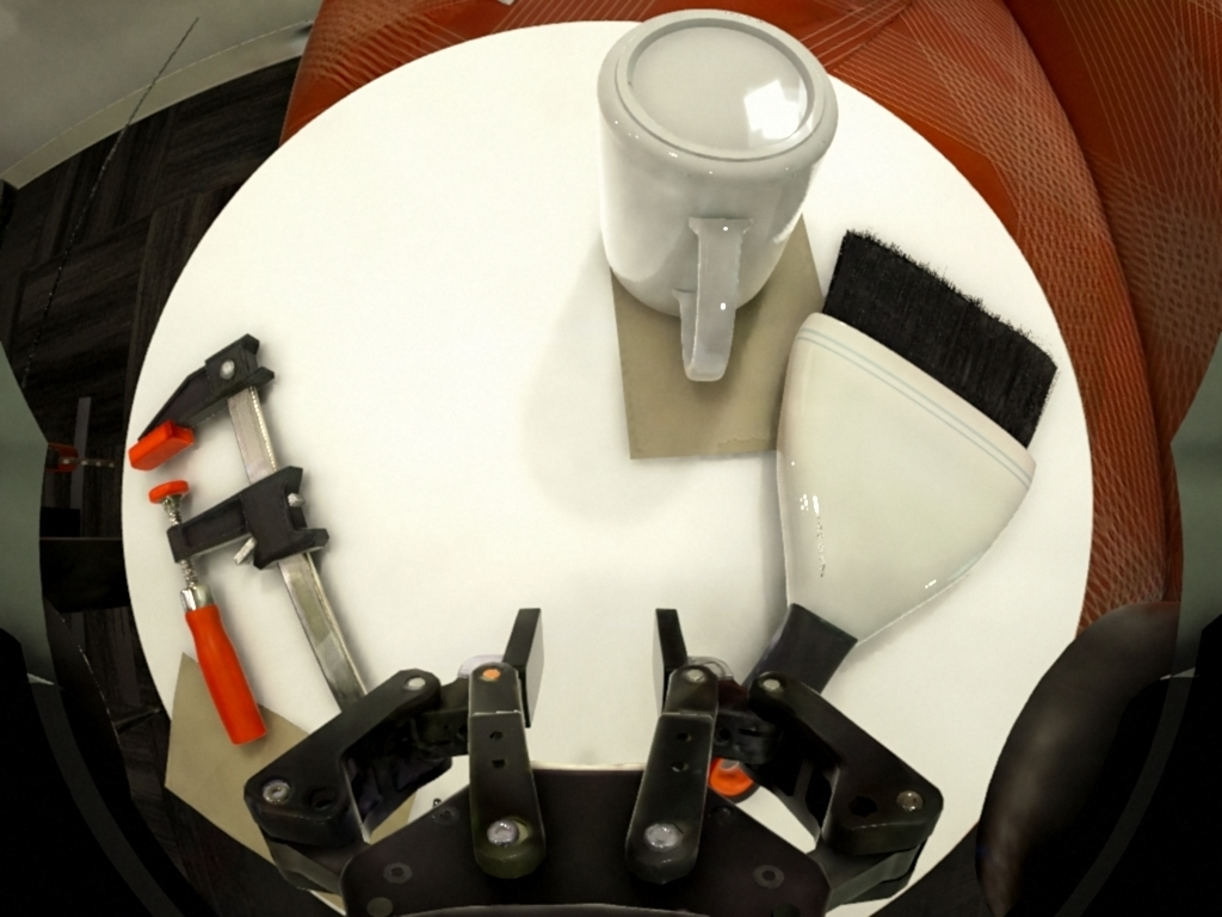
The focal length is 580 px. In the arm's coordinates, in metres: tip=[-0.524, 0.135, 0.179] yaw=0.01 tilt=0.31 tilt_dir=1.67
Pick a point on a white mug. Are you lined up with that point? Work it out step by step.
White mug: pixel (672, 110)
Spot straight below the gripper: (607, 597)
Offset right in the picture ~ 0.025 m
Offset up in the picture ~ 0.165 m
Picture right, in the arm's axes = (cos(yaw), sin(yaw)) = (cos(0.01), sin(0.01)) = (1.000, 0.010)
Picture up, in the arm's axes = (-sin(yaw), cos(yaw)) = (-0.010, 1.000)
Move = offset right * picture right + offset up * picture up = 0.025 * (1.000, 0.010) + 0.165 * (-0.010, 1.000) = (0.023, 0.165) m
Goal = tip + move = (-0.524, 0.135) + (0.023, 0.165) = (-0.501, 0.300) m
Distance to move = sqrt(0.023**2 + 0.165**2) = 0.167 m
Lined up (within 0.02 m)? 0.167 >= 0.02, so no
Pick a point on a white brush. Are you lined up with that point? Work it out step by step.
White brush: pixel (936, 490)
Spot straight below the gripper: (607, 597)
Offset right in the picture ~ 0.150 m
Offset up in the picture ~ 0.047 m
Picture right, in the arm's axes = (cos(yaw), sin(yaw)) = (cos(0.01), sin(0.01)) = (1.000, 0.010)
Picture up, in the arm's axes = (-sin(yaw), cos(yaw)) = (-0.010, 1.000)
Move = offset right * picture right + offset up * picture up = 0.150 * (1.000, 0.010) + 0.047 * (-0.010, 1.000) = (0.150, 0.049) m
Goal = tip + move = (-0.524, 0.135) + (0.150, 0.049) = (-0.374, 0.184) m
Distance to move = sqrt(0.150**2 + 0.049**2) = 0.158 m
Lined up (within 0.02 m)? 0.158 >= 0.02, so no
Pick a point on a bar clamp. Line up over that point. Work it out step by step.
Bar clamp: pixel (198, 392)
Spot straight below the gripper: (607, 597)
Offset right in the picture ~ -0.231 m
Offset up in the picture ~ 0.101 m
Picture right, in the arm's axes = (cos(yaw), sin(yaw)) = (cos(0.01), sin(0.01)) = (1.000, 0.010)
Picture up, in the arm's axes = (-sin(yaw), cos(yaw)) = (-0.010, 1.000)
Move = offset right * picture right + offset up * picture up = -0.231 * (1.000, 0.010) + 0.101 * (-0.010, 1.000) = (-0.232, 0.099) m
Goal = tip + move = (-0.524, 0.135) + (-0.232, 0.099) = (-0.756, 0.234) m
Distance to move = sqrt((-0.232)**2 + 0.099**2) = 0.252 m
Lined up before the move (within 0.02 m)? 0.252 >= 0.02, so no
